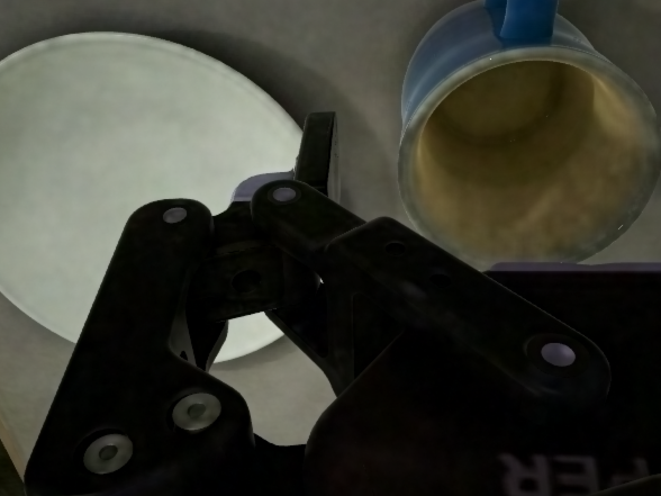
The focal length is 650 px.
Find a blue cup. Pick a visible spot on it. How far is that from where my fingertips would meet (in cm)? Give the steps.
Where the fingertips would meet: at (504, 121), depth ≈ 17.0 cm
Blue cup: at (539, 186), depth ≈ 19.4 cm
Ahead = object depth - fingertip depth = 19.4 - 17.0 = 2.4 cm
Right of the fingertips ≈ 1.6 cm
Down from the fingertips ≈ 1.7 cm
Total distance = √(ahead² + right² + down²) = √(2.4² + 1.6² + 1.7²) = 3.3 cm
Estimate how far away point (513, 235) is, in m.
0.178
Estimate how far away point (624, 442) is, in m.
0.071
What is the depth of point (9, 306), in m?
0.277
